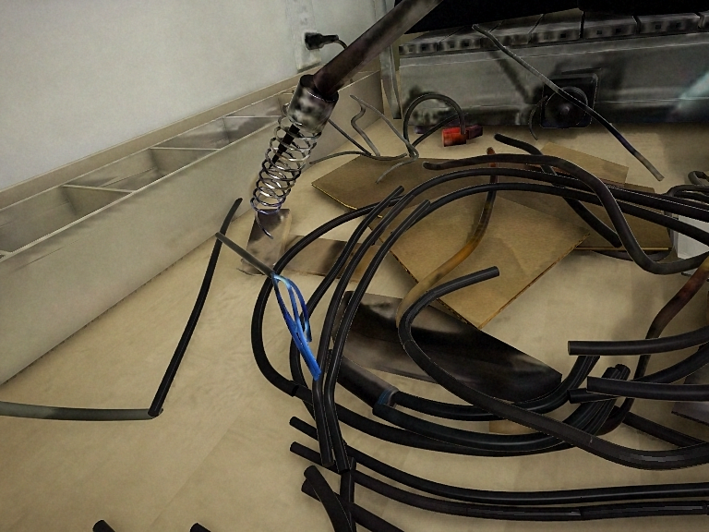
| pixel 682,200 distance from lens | 26.6 cm |
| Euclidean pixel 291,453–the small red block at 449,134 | 44.0 cm |
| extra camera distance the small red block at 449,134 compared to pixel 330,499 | 36.0 cm |
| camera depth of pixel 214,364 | 26.8 cm |
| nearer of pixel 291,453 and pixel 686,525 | Pixel 686,525 |
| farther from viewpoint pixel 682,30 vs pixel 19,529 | Pixel 682,30 |
